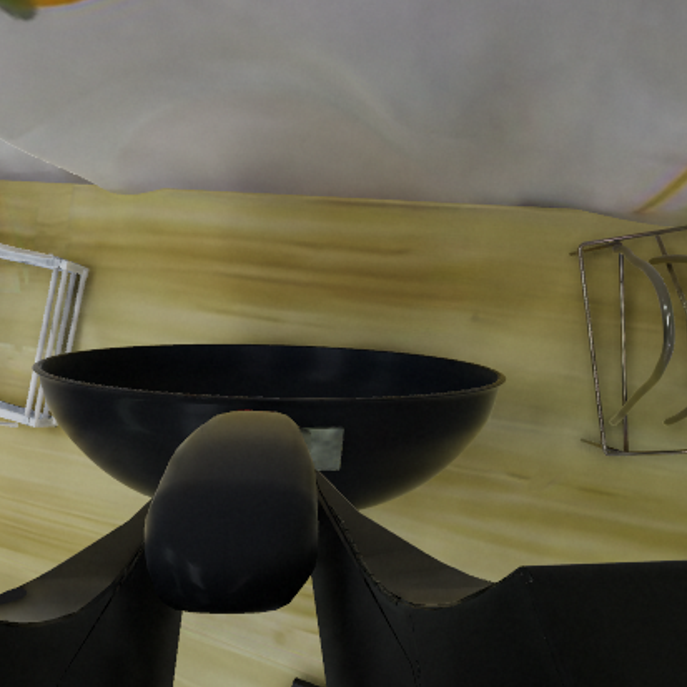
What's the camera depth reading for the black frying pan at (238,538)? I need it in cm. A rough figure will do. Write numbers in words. eight centimetres
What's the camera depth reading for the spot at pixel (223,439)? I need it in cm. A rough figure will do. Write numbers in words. eleven centimetres
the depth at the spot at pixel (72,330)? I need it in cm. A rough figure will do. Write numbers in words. sixty centimetres
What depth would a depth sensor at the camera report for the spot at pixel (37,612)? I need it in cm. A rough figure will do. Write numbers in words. six centimetres
